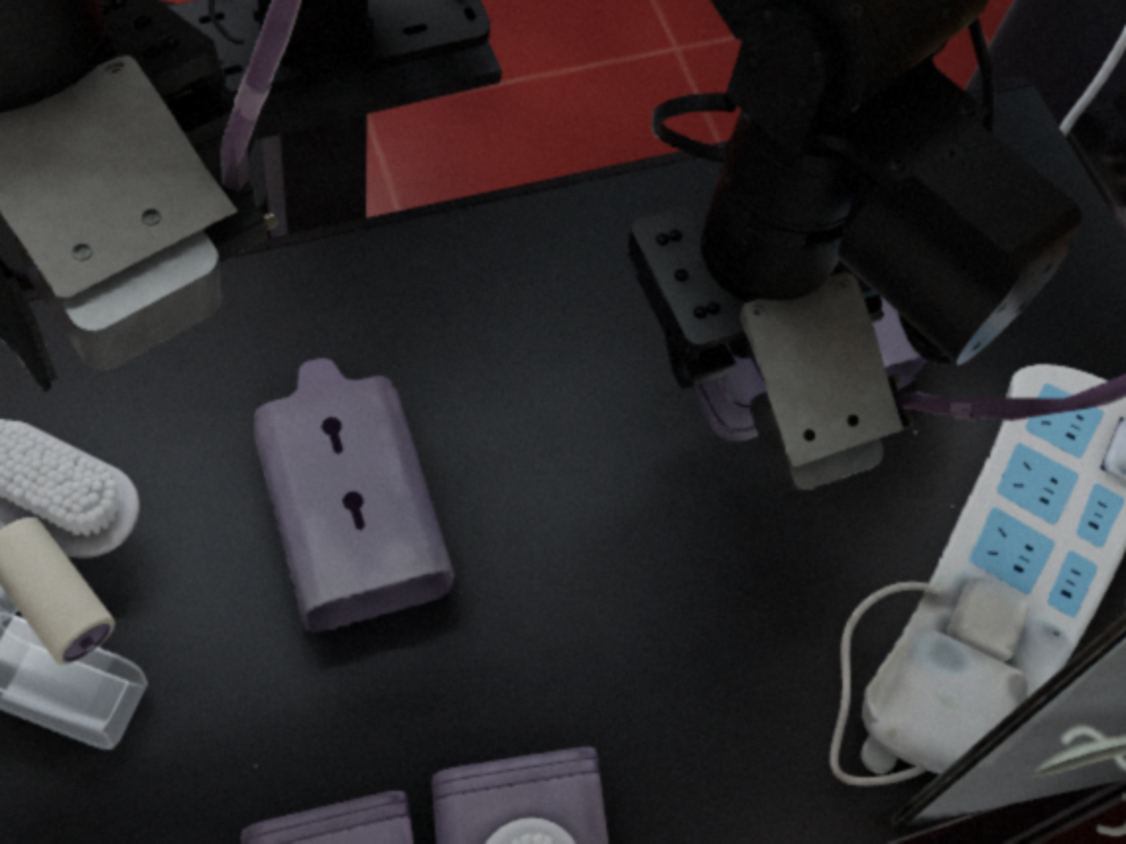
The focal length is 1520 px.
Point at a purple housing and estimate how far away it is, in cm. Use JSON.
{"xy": [380, 516], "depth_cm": 72.8}
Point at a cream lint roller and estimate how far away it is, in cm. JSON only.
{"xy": [85, 624], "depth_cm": 65.9}
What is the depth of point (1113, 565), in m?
0.756
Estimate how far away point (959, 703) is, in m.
0.703
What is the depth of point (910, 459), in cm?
81.6
